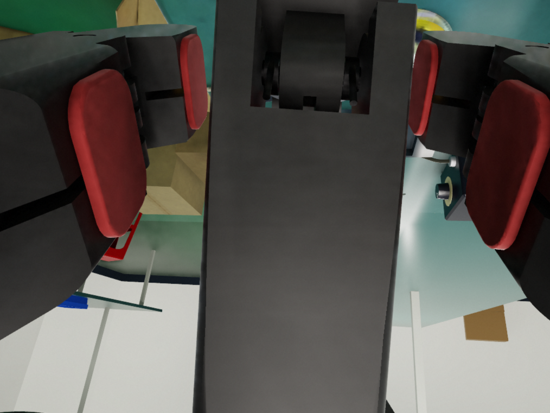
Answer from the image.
- Find the distance between point x=163, y=118 and the camera. (Unit: cm) Reply in plain English.
- About 13.2 centimetres from the camera.
- Depth comparison between point x=484, y=2 and point x=212, y=161: which is farther? Reply in plain English.
- Point x=484, y=2 lies farther out.
- How far into the scene is point x=308, y=300, counting from the camera (cm)? Reply in plain English.
- The camera is 7.4 centimetres from point x=308, y=300.
- Compared with point x=322, y=161, is point x=475, y=275 farther from the camera? Yes or no?
- Yes
- Give me the depth of point x=68, y=102. (Unit: cm) Reply in plain English.
- 6.7 centimetres from the camera.
- how far is point x=484, y=2 from point x=68, y=102 in real life
(Unit: cm) Reply in plain English.
- Straight line: 36.5 centimetres.
- Give an estimate of the distance between point x=163, y=118 and point x=322, y=161. (Unit: cm) Reply in plain English.
- About 8.2 centimetres, straight-line.
